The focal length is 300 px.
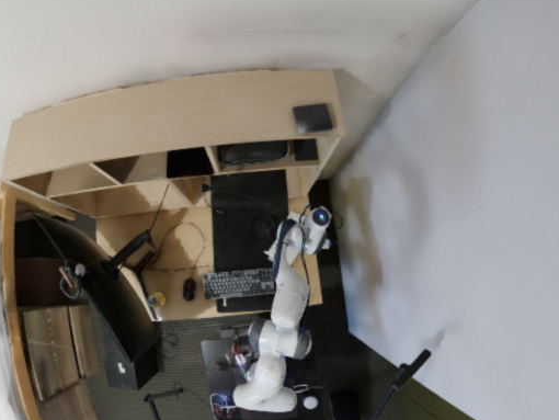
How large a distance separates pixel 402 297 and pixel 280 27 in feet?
4.050

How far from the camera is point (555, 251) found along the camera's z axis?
1.581 ft

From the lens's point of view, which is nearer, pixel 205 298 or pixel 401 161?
pixel 401 161

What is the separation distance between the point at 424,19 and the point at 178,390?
170.1 centimetres

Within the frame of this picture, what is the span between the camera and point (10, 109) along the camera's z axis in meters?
0.799

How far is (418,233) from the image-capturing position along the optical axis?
113.1 cm

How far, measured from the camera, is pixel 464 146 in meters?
0.793

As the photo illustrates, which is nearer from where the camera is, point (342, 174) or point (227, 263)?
point (227, 263)

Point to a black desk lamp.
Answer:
(260, 224)

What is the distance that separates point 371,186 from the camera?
156.1cm

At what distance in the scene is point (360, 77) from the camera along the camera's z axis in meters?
1.032

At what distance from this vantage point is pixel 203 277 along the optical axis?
4.804ft

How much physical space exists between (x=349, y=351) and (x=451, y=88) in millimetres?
2063

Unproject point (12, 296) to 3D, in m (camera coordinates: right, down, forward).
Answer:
(-1.635, 0.494, 1.272)

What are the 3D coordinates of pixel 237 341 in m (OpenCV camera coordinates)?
(-0.230, 0.683, 1.461)

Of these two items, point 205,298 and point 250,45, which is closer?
point 250,45

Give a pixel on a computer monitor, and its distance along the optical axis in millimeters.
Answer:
(112,303), 995 millimeters

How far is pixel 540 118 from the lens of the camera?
486 mm

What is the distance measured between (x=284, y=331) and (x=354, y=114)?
0.990 m
